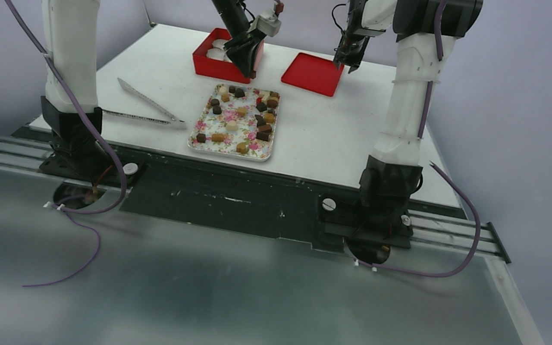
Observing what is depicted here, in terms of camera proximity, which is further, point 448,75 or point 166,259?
point 448,75

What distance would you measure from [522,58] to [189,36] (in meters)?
1.08

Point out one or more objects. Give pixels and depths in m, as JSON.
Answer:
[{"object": "red box lid", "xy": [322, 72], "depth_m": 0.851}]

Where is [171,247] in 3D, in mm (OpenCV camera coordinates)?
(-196, 140, 403)

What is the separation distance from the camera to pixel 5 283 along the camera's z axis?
13.55 inches

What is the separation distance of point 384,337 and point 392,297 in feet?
0.22

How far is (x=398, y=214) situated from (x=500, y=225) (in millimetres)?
242

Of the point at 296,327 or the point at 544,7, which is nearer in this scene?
the point at 296,327

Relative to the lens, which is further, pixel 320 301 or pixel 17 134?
pixel 17 134

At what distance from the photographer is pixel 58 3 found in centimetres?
29.3

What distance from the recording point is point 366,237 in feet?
1.46

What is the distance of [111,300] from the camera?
34.6 cm

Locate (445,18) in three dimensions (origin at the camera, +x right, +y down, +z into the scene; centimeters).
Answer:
(23.8, -21.5, 30.1)

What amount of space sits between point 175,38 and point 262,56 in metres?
0.37

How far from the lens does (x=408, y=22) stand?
30.9 centimetres

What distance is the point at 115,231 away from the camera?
41.0cm

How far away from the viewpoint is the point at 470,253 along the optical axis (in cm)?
35.7

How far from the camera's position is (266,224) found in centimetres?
44.8
